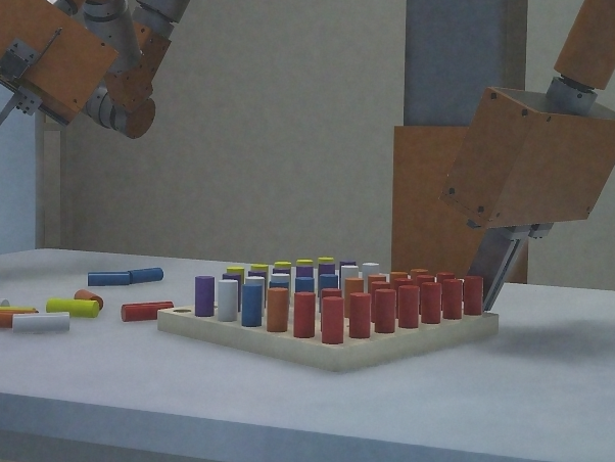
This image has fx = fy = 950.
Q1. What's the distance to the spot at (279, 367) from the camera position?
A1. 616 mm

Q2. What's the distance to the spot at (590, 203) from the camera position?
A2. 754 mm

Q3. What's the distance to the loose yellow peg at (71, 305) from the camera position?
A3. 783 mm

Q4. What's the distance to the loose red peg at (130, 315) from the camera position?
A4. 764 mm

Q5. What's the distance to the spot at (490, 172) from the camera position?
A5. 644 mm

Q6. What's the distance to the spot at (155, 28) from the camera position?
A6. 1315 mm

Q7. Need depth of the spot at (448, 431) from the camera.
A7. 479 mm

